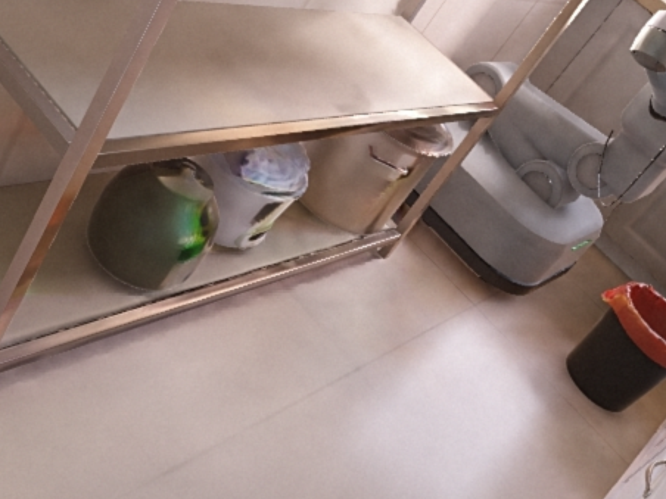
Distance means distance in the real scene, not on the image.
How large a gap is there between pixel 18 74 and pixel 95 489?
650 mm

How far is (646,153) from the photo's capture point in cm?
236.7

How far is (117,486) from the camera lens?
1.453 metres

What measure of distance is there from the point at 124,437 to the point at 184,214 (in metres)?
0.386

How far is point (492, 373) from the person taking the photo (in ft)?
7.528

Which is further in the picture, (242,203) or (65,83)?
(242,203)

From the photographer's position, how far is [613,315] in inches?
94.57

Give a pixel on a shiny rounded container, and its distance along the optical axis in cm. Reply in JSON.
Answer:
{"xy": [142, 208], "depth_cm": 155.5}

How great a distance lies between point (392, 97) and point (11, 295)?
0.872 meters

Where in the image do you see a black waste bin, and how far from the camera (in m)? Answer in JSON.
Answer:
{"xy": [626, 365], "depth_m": 2.371}

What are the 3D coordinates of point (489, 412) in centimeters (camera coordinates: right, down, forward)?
(36.7, 38.1, 216.3)

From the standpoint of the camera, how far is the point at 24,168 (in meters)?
1.671

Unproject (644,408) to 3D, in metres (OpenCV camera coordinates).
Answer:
(0.875, 0.444, 2.598)

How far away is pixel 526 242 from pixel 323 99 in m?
1.002

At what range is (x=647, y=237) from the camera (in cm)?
309.3

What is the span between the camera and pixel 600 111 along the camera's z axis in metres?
3.095

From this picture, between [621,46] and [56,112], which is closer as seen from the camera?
[56,112]

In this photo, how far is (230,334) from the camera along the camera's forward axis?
185.6cm

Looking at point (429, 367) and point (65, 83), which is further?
point (429, 367)
